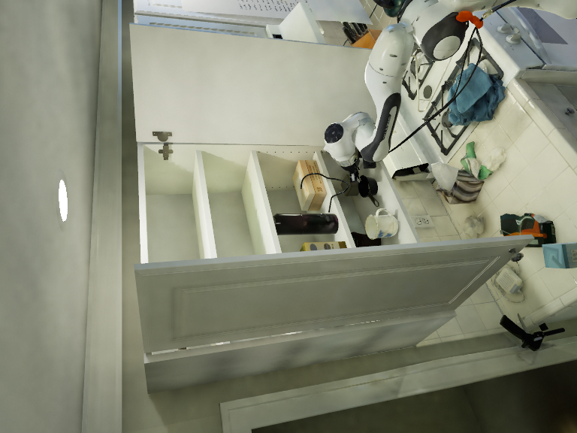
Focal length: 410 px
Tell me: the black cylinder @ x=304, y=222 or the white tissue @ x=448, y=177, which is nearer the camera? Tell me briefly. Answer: The black cylinder, it seems.
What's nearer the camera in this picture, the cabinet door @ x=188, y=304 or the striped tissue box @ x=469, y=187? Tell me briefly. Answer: The cabinet door, it seems.
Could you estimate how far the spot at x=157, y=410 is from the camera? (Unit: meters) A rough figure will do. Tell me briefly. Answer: About 1.2 m.
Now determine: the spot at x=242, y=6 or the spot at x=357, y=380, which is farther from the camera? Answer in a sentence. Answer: The spot at x=242, y=6 is the farther one.
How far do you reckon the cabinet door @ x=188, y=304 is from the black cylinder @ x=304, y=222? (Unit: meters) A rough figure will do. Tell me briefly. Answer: ~0.7 m
